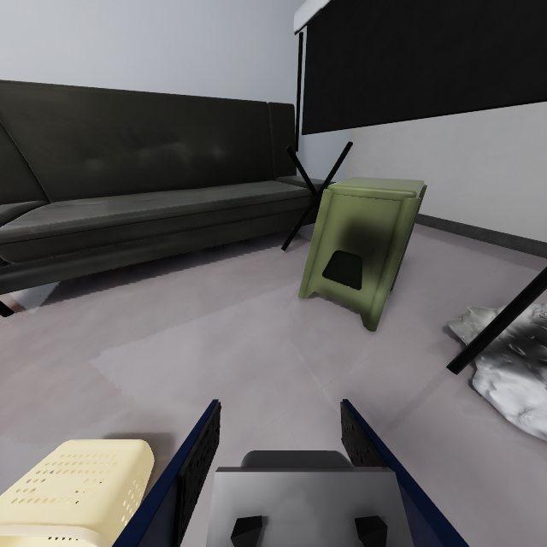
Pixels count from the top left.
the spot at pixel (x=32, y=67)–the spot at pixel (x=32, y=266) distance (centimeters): 101.8
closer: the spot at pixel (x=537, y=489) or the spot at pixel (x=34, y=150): spot at pixel (x=537, y=489)
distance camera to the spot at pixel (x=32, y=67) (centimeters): 85.2
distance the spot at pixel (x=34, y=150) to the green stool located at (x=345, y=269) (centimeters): 154.8
